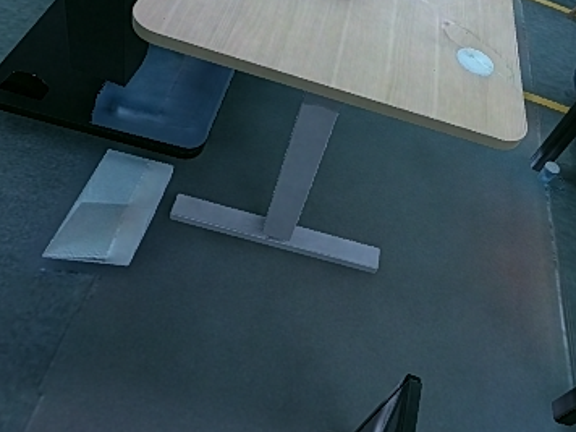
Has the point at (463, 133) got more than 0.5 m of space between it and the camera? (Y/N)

Y

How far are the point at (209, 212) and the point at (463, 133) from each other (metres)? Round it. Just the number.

0.8

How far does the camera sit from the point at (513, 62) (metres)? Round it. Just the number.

1.1

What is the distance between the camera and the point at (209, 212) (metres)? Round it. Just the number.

1.6

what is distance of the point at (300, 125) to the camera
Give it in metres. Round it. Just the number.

1.3

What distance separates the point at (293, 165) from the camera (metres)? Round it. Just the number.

1.4

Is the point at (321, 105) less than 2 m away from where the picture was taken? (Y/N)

Y

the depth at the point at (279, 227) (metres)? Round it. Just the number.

1.6

